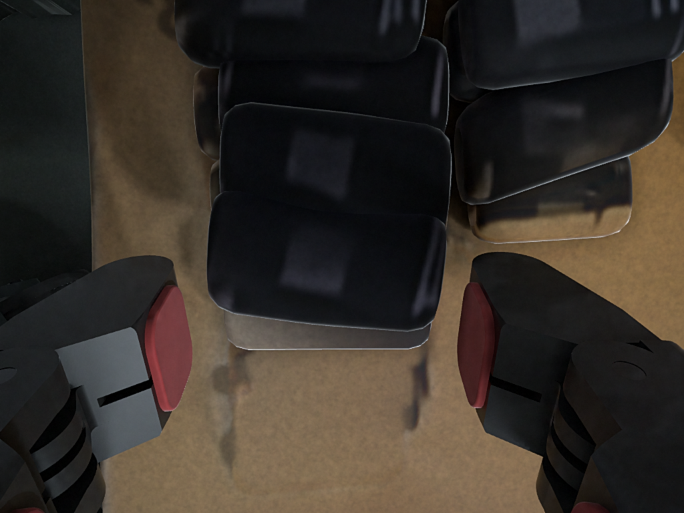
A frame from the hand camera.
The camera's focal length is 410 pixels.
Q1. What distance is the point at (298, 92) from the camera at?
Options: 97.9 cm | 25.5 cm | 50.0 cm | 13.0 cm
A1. 13.0 cm

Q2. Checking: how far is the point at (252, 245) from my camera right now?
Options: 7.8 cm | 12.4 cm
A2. 12.4 cm

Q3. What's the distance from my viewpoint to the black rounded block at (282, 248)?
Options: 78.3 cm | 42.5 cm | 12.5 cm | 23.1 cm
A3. 12.5 cm

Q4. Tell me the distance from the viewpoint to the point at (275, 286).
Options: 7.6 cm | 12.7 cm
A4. 12.7 cm

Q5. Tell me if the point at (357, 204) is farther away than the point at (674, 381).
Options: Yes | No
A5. Yes

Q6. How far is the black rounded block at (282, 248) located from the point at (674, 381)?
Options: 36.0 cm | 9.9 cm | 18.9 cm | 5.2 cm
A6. 9.9 cm

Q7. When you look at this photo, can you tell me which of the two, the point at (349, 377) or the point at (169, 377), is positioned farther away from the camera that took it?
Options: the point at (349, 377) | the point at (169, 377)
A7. the point at (349, 377)

